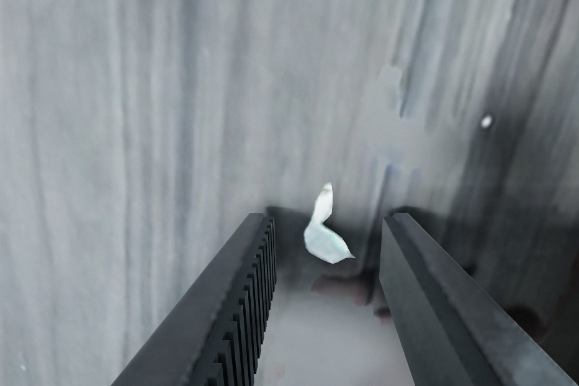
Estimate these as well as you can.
In this image, the depth of point (43, 110) is roughly 0.097 metres.
The horizontal offset in the image from the tool tip to point (548, 38) is 0.059 metres right.
To center on point (43, 110), the arm must translate left.
Between point (251, 54) and the tiny white scrap, the closer to the fingers is the tiny white scrap.
The image puts point (548, 38) at a depth of 0.091 metres.
